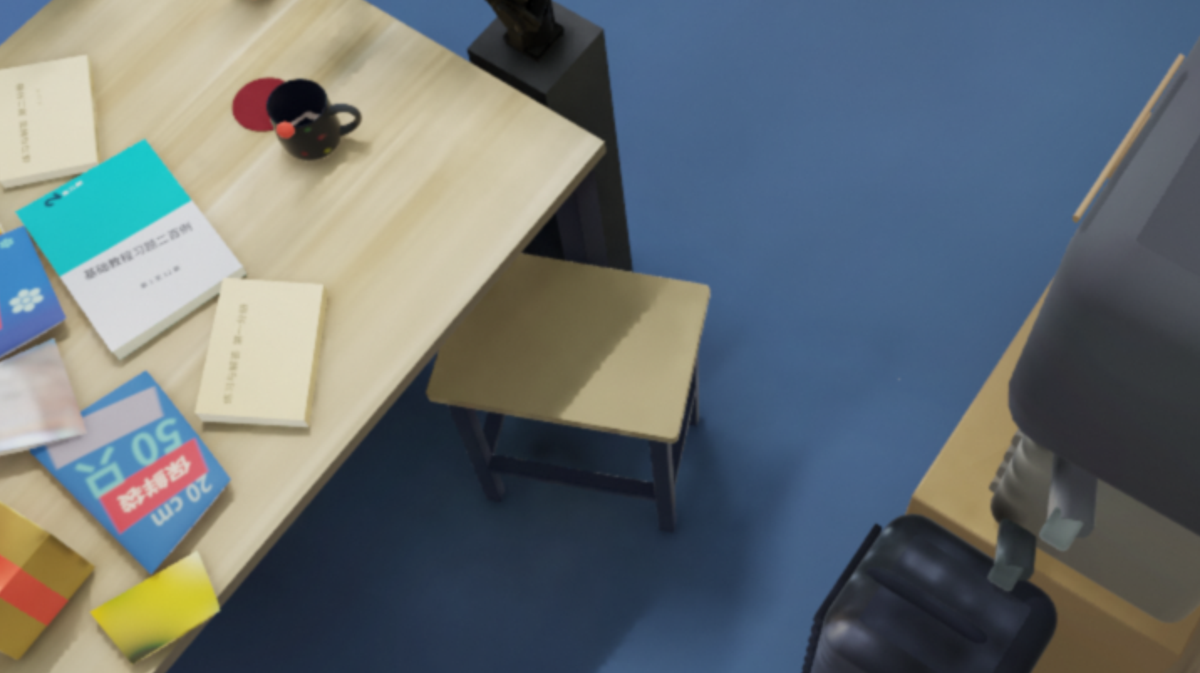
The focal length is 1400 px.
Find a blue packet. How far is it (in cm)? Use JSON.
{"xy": [141, 496], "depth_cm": 168.9}
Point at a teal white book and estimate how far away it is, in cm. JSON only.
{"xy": [156, 241], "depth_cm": 184.2}
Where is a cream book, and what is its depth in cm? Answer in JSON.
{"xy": [39, 116], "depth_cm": 191.9}
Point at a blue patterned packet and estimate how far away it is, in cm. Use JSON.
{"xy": [17, 305], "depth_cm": 178.6}
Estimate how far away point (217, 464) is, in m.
1.715
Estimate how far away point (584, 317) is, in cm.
214.6
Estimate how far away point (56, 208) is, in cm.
185.6
